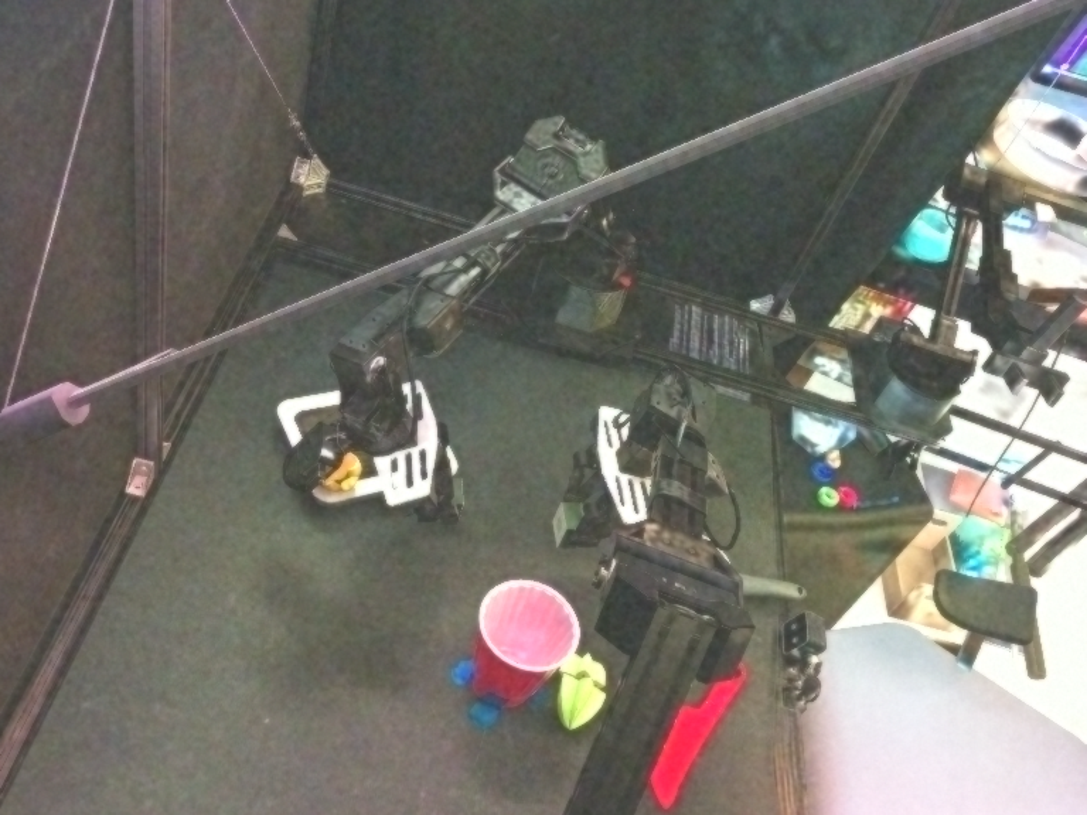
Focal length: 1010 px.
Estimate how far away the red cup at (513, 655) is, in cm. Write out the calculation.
True size ≈ 15.6 cm
Endpoints: (478, 727), (548, 587)
Size in pixels = √((548 − 478)² + (727 − 587)²) = 157 px
Depth = focal length × true size / size in pixels = 1010 × 15.6 / 157 = 100.4 cm
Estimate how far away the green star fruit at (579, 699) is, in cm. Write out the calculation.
True size ≈ 5.0 cm
Endpoints: (575, 728), (584, 677)
Size in pixels = √((584 − 575)² + (728 − 677)²) = 52 px
Depth = focal length × true size / size in pixels = 1010 × 5.0 / 52 = 97.1 cm
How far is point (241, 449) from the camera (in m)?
1.148
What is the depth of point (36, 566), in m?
0.834
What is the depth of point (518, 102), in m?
1.419
